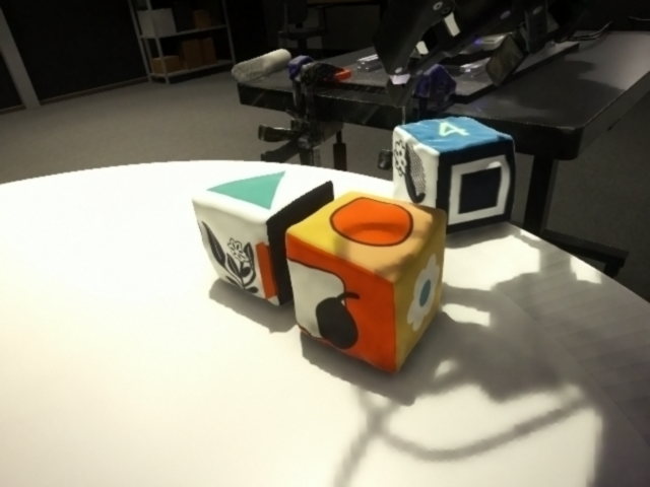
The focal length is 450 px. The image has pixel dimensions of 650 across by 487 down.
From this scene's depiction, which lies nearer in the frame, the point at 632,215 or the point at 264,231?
the point at 264,231

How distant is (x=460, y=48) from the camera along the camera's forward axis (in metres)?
0.275

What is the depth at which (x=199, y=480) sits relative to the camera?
224 millimetres

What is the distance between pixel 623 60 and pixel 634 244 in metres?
1.155

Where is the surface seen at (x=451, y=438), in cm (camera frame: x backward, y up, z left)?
(-23.2, -10.1, -6.5)

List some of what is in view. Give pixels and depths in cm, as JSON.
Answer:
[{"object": "square plush toy", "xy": [445, 172], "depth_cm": 36.8}]

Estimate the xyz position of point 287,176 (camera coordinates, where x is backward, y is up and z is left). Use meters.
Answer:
(-0.344, 0.052, 0.028)

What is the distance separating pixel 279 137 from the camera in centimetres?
71.8

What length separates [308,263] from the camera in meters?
0.264

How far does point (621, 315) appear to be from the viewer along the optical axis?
0.299m

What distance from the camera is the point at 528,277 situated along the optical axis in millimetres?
342

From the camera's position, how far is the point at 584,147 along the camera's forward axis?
1.720ft

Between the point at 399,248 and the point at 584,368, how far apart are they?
0.429 ft

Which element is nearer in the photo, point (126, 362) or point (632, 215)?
point (126, 362)

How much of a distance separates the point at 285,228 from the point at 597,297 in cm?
22.3

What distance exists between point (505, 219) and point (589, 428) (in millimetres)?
214

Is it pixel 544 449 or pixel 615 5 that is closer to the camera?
pixel 544 449

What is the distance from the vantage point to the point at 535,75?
2.356 ft
